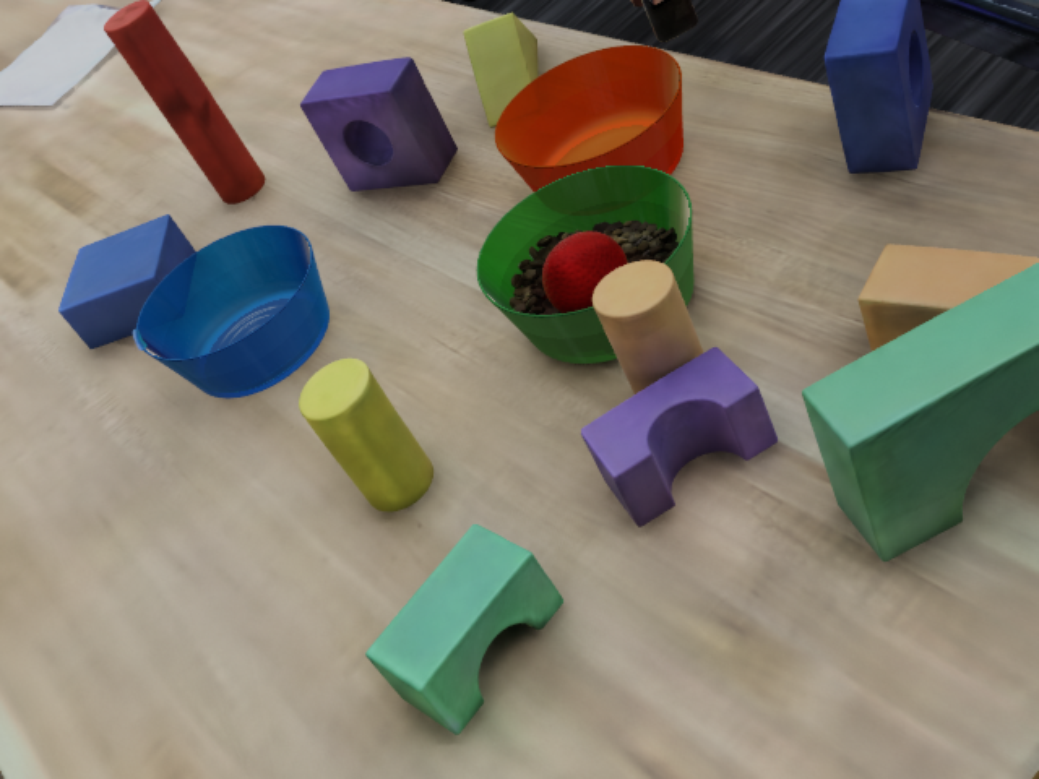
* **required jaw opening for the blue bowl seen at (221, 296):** 4.5 inches
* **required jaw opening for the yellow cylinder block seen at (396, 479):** 1.5 inches
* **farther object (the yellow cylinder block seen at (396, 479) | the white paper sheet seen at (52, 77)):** The white paper sheet
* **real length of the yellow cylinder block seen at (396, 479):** 3.3 inches
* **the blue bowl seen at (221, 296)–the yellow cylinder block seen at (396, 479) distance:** 10.0 inches
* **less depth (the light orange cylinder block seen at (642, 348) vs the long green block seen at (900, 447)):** The long green block
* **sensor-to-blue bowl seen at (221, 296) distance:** 30.7 inches
